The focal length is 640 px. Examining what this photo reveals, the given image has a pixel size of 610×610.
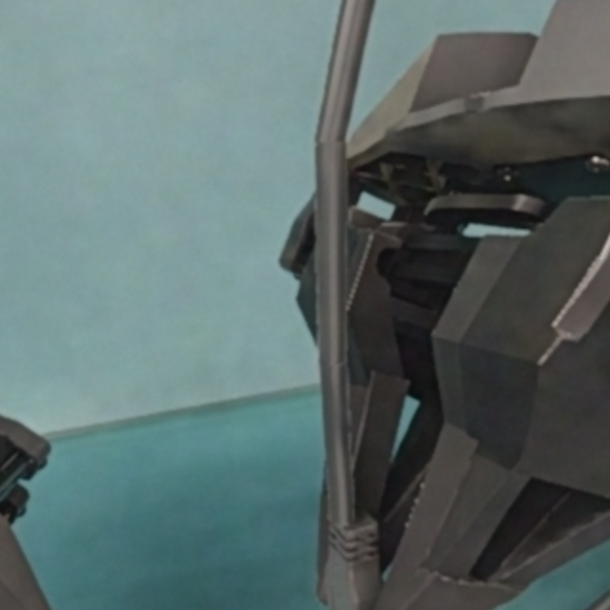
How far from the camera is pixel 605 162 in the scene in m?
0.143

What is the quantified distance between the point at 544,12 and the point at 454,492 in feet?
1.125

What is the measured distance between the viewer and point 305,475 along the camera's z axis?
32.8cm

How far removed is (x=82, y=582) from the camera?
0.833 feet

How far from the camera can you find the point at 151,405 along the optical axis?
39.7cm

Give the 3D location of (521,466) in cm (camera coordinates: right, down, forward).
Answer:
(3.5, 2.9, 11.8)

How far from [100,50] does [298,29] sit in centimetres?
10.3

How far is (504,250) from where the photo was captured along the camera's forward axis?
0.397 ft

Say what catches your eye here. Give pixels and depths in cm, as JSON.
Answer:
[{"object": "black usb plug", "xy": [347, 593], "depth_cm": 14.1}]

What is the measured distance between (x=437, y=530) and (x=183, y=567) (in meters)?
0.170

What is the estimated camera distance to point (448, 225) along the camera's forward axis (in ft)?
0.583

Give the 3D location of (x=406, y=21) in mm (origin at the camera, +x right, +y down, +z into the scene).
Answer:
(43, -136, 393)

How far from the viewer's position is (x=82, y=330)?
388mm

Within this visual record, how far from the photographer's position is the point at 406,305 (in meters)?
0.162
